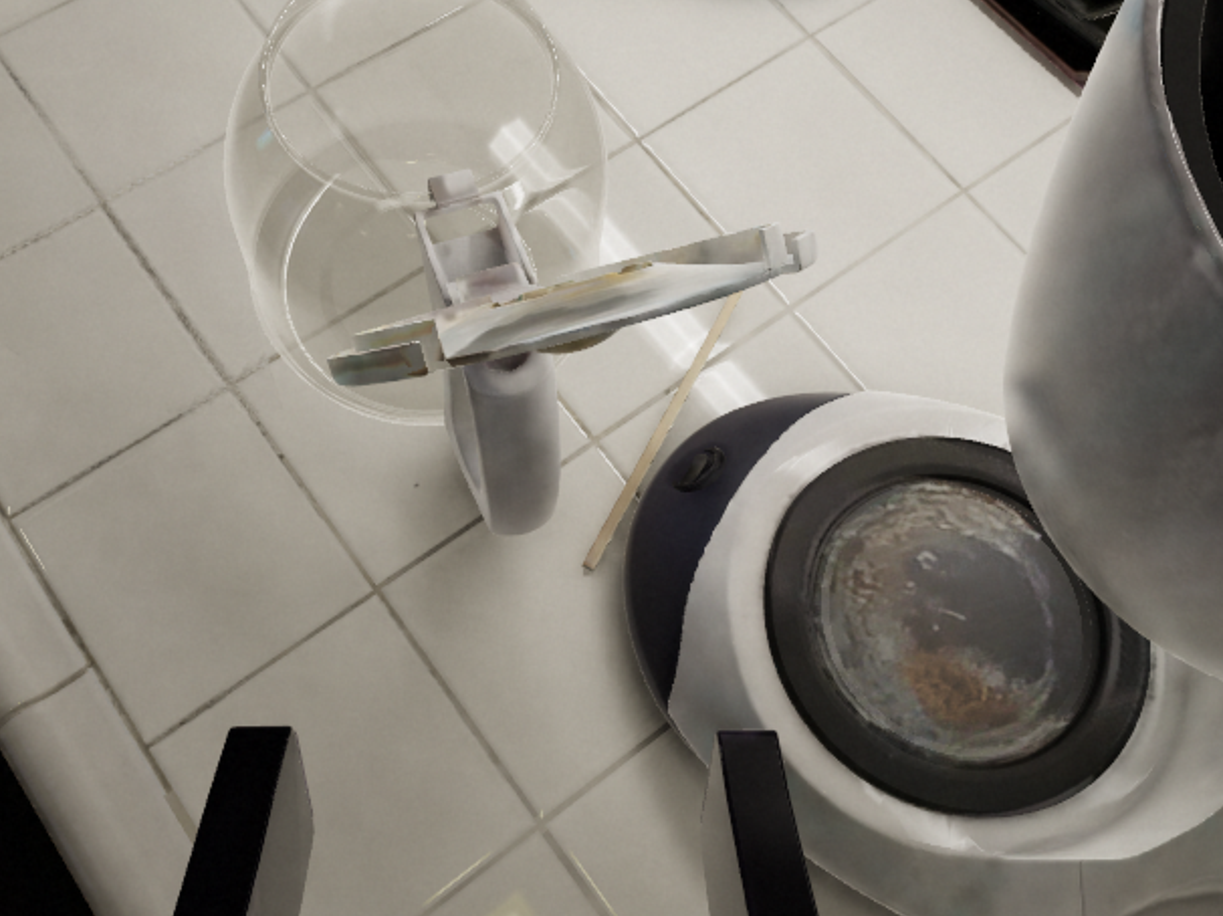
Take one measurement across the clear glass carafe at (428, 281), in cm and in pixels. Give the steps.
Physical size: about 15.2 cm
Opposite edges: (333, 399), (587, 86)
Size in the image = sqrt((587 - 333)^2 + (399 - 86)^2) = 403 px
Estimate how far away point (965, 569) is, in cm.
37.9
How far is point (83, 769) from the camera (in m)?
0.392
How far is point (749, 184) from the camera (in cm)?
49.6
